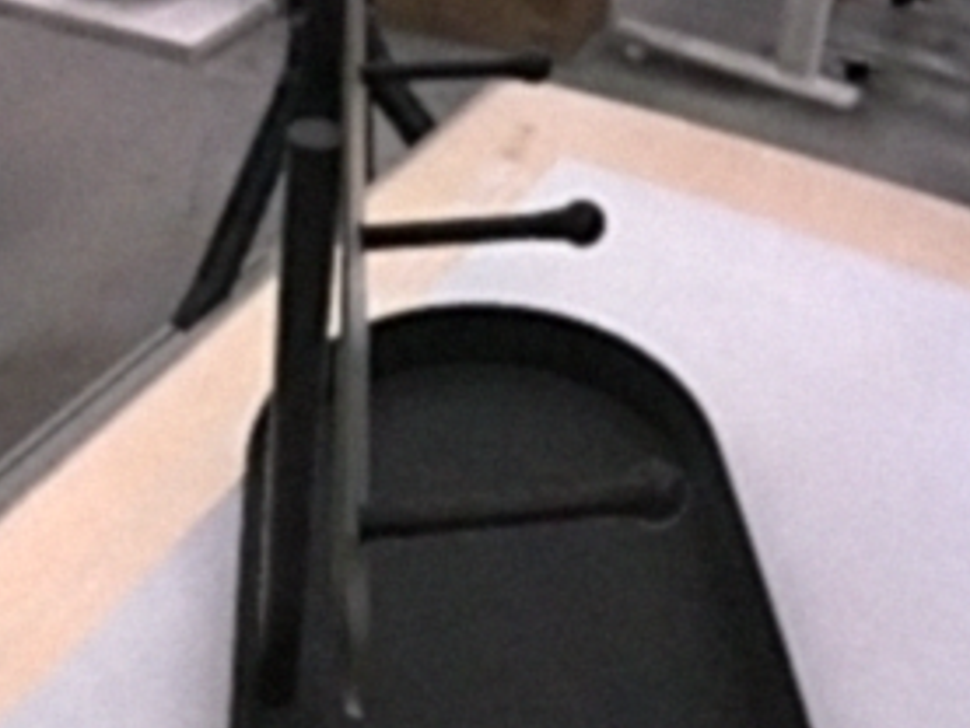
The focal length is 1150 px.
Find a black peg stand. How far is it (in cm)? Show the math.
Pixel: (537, 481)
Edges: (238, 536), (762, 567)
Span in the image = √((762 − 238)² + (567 − 536)²) = 525 px
Physical span ≈ 16.6 cm
Distance = focal length × physical span / span in the image = 1150 × 16.6 / 525 = 36.4 cm
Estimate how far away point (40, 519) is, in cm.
41.5
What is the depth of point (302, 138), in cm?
21.7
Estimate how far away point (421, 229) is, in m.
0.193
